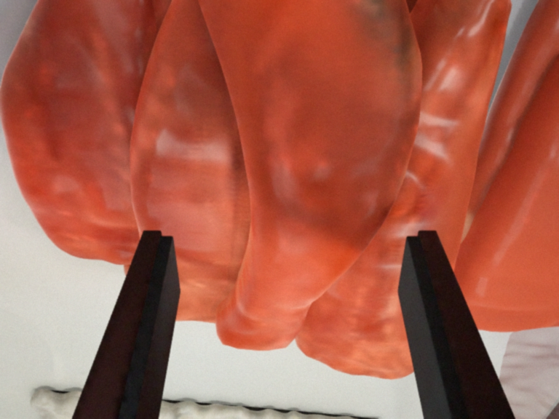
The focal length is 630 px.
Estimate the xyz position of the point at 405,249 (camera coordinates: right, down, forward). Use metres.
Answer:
(0.031, 0.010, 0.152)

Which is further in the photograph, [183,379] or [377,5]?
[183,379]

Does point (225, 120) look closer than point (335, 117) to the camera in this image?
No

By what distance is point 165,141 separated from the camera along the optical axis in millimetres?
172

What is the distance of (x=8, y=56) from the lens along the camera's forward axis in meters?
0.190

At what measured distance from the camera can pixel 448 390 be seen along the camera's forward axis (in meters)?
0.116

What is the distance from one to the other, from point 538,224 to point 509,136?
0.097 feet

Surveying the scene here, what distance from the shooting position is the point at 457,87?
0.155m

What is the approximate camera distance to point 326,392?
0.340 meters

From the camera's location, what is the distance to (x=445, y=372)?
0.119 meters

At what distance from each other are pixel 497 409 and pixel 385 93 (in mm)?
69

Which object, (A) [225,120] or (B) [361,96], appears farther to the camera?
(A) [225,120]

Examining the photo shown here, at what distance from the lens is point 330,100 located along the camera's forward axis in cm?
14.2

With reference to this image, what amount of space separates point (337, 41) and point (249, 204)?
0.062 metres

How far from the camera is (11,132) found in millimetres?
188

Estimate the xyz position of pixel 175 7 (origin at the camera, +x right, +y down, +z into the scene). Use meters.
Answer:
(-0.026, -0.050, 0.156)

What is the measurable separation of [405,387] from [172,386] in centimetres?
12.5
